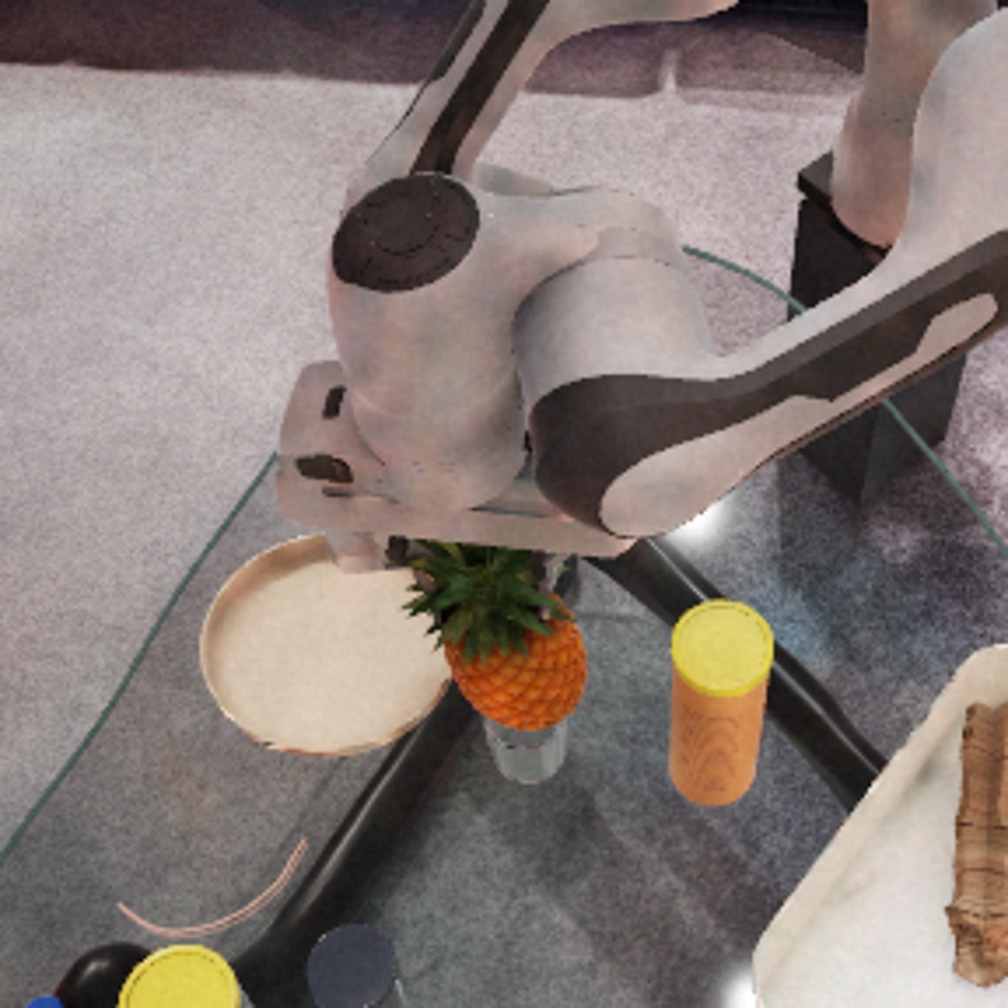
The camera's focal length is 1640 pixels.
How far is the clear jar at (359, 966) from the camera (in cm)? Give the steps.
True span ≈ 6.0 cm
Edges: (308, 966), (399, 966)
Span in the image = 399 − 308 = 91 px
Distance from the camera = focal length × true span ÷ span in the image = 1640 × 6.0 ÷ 91 = 108.1 cm
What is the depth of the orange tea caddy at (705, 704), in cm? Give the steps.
True span ≈ 6.2 cm
Edges: (672, 703), (762, 706)
Span in the image = √((762 − 672)² + (706 − 703)²) = 90 px
Distance from the camera = focal length × true span ÷ span in the image = 1640 × 6.2 ÷ 90 = 113.0 cm
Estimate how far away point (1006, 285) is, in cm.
74.6
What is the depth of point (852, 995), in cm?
115.9
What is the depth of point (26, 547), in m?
1.796
